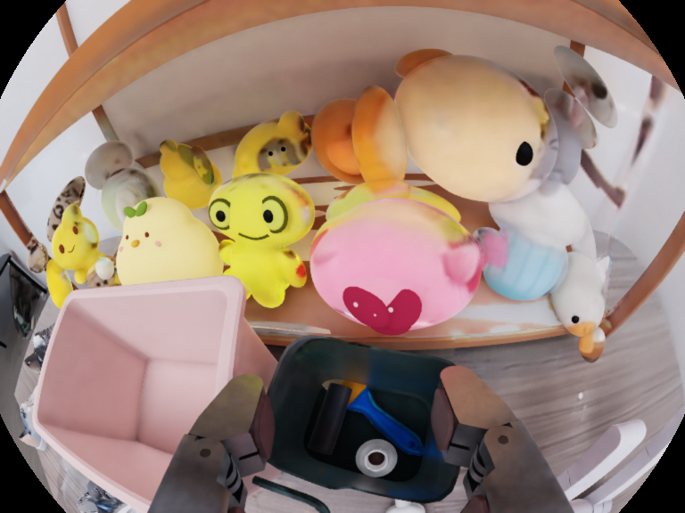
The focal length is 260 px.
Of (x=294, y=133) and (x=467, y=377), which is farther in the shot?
(x=294, y=133)

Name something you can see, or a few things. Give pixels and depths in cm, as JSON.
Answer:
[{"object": "white goose plush", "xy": [584, 319], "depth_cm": 21.5}, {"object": "yellow plush", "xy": [281, 205], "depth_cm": 26.6}, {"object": "pink plush toy", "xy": [422, 246], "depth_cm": 20.7}, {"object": "large peach plush", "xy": [480, 151], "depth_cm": 21.7}]

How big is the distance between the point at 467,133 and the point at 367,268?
165mm

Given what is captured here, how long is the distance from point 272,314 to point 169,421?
10.04 inches

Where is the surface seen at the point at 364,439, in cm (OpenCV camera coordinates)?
(2.6, 22.2, 26.0)

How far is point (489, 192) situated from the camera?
0.251 m

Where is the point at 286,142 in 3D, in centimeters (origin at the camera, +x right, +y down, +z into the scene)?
(-8.4, -17.2, 35.9)

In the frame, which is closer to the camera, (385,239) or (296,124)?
(385,239)

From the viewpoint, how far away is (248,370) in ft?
0.700

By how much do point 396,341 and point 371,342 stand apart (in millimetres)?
29

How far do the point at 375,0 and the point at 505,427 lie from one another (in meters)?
0.360

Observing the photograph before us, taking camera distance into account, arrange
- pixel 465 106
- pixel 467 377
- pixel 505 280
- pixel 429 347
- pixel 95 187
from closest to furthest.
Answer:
pixel 467 377 < pixel 465 106 < pixel 505 280 < pixel 429 347 < pixel 95 187

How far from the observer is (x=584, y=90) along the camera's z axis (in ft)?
0.542

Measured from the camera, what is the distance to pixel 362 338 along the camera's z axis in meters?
0.293

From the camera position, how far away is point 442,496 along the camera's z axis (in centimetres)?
12.2

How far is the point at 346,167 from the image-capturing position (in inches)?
13.11

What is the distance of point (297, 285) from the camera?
30.1 centimetres

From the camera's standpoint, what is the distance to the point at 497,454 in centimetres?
6.6
